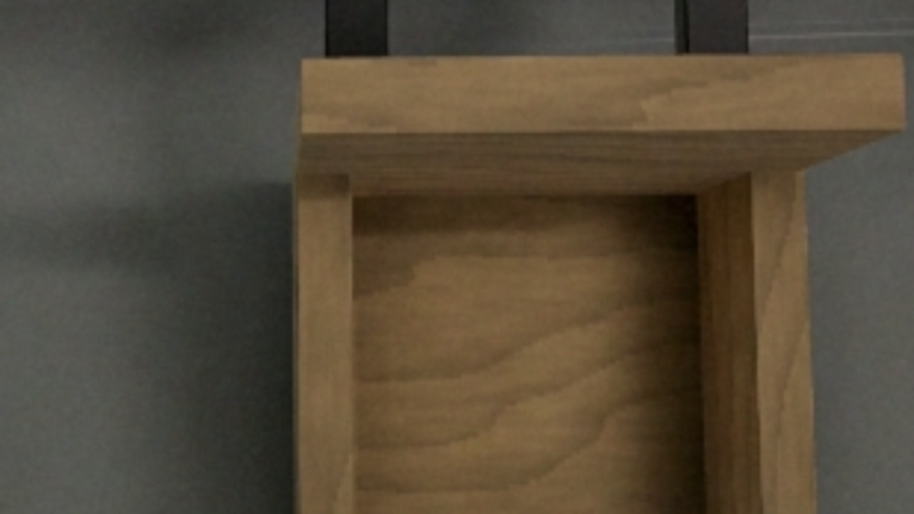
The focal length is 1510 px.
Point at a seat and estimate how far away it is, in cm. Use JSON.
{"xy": [610, 403], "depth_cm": 15.2}
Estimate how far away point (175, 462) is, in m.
0.163
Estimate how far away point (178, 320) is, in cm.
16.9
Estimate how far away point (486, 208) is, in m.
0.153
